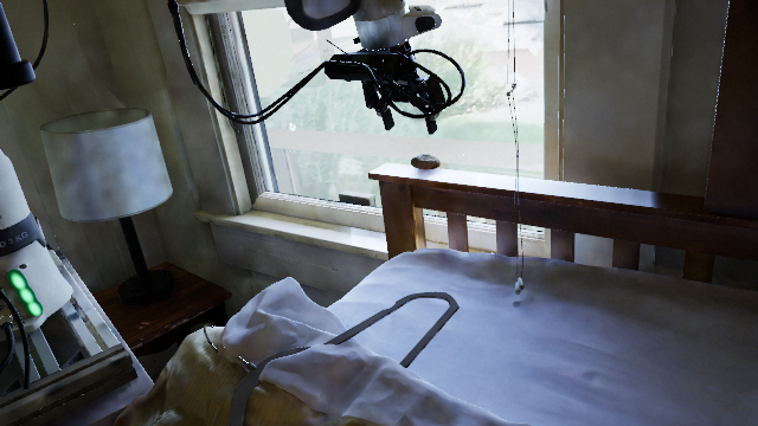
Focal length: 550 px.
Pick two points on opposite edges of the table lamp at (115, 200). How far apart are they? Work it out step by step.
Actual size: about 53.8 cm
Edges: (93, 111), (142, 303)
Apparent size = sqrt((142 - 93)^2 + (303 - 111)^2) = 198 px
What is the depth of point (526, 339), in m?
0.726
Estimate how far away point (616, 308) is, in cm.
75.6
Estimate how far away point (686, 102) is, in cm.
81.8
